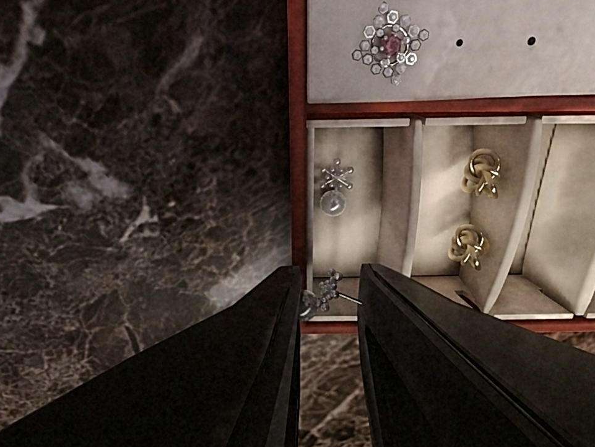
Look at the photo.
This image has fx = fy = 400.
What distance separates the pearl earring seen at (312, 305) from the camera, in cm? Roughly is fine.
9 cm.
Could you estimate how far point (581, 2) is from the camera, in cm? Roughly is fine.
8 cm.
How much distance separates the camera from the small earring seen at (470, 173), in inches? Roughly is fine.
4 in.
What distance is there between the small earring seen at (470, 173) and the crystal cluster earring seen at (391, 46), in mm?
41 mm.
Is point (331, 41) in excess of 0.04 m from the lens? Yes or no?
Yes.
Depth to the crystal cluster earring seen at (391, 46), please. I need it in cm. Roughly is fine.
8 cm.
